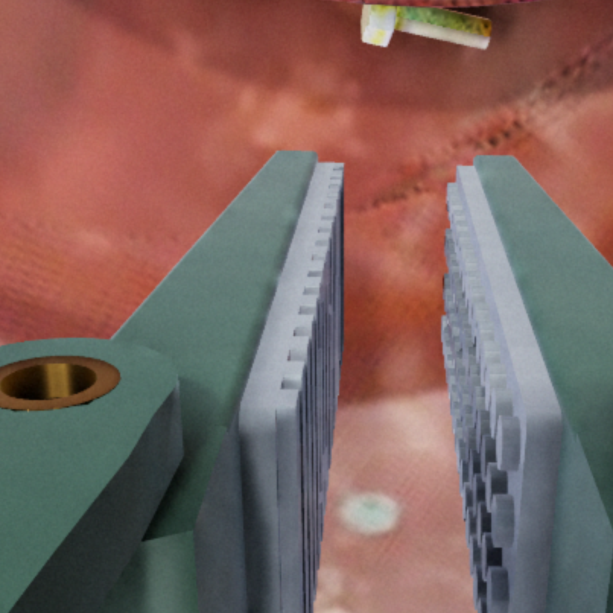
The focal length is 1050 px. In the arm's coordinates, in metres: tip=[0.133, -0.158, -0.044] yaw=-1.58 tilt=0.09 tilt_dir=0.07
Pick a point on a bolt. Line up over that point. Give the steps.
Bolt: at (376, 22)
Going straight down, the gripper lands at: (394, 209)
Gap right in the picture: about -0.002 m
Gap up in the picture: about 0.026 m
Picture right, in the arm's axes = (cos(yaw), sin(yaw)) = (cos(-1.58), sin(-1.58)) = (-0.009, -1.000)
Picture up, in the arm's axes = (-sin(yaw), cos(yaw)) = (1.000, -0.009)
Move = gap right * picture right + gap up * picture up = -0.002 * (-0.009, -1.000) + 0.026 * (1.000, -0.009) = (0.026, 0.002) m
Goal = tip + move = (0.133, -0.158) + (0.026, 0.002) = (0.159, -0.156) m
Length of the move = sqrt(0.026^2 + 0.002^2) = 0.026 m
Lined up to begin with (within 0.02 m)? 0.026 >= 0.02, so no
